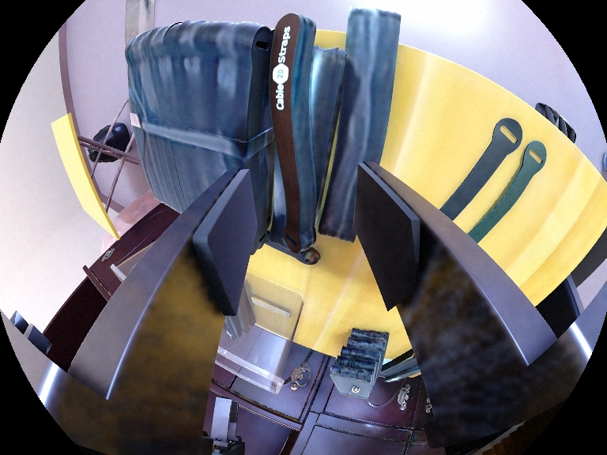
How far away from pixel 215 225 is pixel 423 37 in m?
0.70

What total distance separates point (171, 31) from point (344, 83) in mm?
131

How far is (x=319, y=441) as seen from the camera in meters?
0.40

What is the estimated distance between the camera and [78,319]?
608 millimetres

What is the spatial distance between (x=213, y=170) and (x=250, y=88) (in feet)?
0.23

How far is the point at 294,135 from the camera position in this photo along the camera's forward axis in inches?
5.19

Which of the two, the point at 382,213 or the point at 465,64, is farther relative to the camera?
the point at 465,64

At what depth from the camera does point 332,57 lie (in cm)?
10.9

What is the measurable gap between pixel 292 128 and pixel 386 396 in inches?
29.78

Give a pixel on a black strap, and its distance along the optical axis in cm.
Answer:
[483, 168], 12.9 cm

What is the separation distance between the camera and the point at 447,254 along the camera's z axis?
28 mm

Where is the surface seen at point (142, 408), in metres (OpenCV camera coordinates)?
(-0.018, 0.020, 0.013)

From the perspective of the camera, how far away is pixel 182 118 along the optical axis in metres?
0.13

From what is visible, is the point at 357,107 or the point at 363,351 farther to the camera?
the point at 363,351

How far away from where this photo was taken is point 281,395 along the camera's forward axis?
48.0 cm

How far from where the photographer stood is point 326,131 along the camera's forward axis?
0.14m

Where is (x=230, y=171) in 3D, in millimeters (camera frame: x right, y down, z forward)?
(-23, -18, 64)

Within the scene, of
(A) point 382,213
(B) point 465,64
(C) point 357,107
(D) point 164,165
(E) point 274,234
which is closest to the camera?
(A) point 382,213
